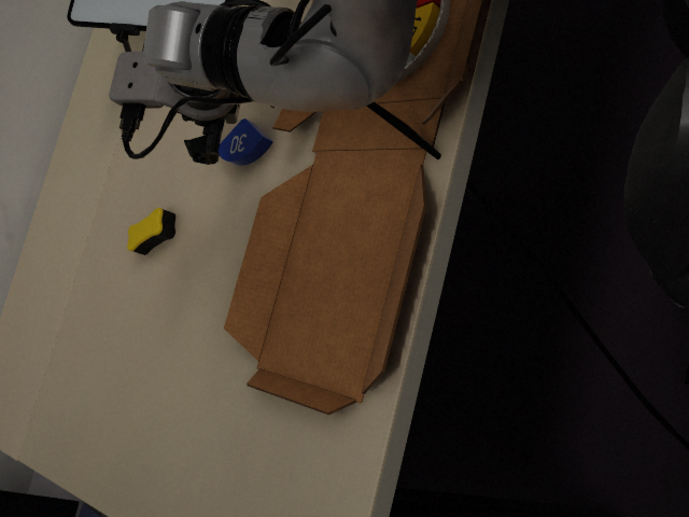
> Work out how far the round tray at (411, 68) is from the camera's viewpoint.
68.6cm
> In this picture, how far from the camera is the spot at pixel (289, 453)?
67.1cm
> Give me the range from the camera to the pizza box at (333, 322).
67.4cm
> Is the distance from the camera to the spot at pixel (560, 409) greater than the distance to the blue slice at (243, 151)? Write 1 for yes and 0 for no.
1
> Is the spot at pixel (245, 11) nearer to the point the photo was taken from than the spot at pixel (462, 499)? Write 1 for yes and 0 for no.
1
